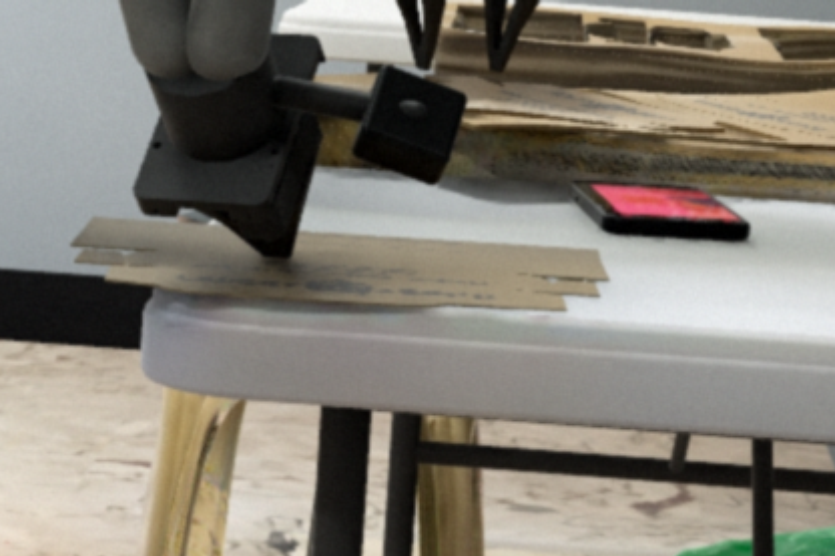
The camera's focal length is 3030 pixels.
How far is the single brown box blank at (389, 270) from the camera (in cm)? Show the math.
Actual span ≈ 24.5 cm
Edge pixels: (82, 251), (596, 284)
Span in pixels = √((596 - 82)² + (284 - 251)²) = 515 px
Depth = focal length × actual span / span in pixels = 3030 × 24.5 / 515 = 144.1 cm
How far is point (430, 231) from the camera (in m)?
1.60
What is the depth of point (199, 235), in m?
1.52
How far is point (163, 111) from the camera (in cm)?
135.3
